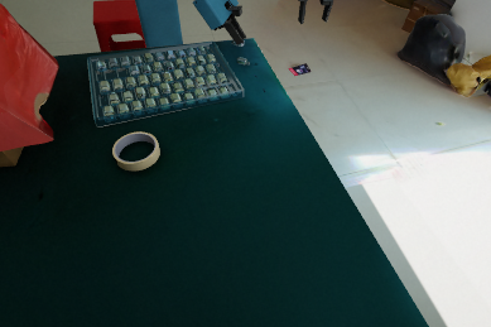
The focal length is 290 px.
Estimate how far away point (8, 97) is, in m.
0.498
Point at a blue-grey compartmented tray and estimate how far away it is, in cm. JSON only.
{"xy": [100, 104], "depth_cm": 68.7}
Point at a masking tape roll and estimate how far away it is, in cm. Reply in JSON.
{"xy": [140, 166], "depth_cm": 57.8}
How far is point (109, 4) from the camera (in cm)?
160.8
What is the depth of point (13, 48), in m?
0.542
